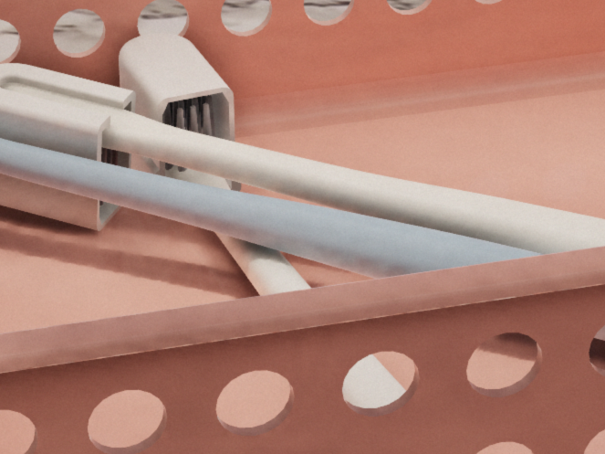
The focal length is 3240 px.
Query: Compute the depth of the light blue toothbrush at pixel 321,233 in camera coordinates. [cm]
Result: 51.3
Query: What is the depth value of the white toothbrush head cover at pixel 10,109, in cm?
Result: 53.6
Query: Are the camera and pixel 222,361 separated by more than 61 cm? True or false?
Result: false
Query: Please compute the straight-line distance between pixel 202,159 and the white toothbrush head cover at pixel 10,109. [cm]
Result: 3.3
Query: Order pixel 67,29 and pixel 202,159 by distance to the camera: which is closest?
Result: pixel 202,159
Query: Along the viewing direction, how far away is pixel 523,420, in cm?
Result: 38.0
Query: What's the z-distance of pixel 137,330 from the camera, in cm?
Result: 35.6
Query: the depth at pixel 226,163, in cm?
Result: 53.1
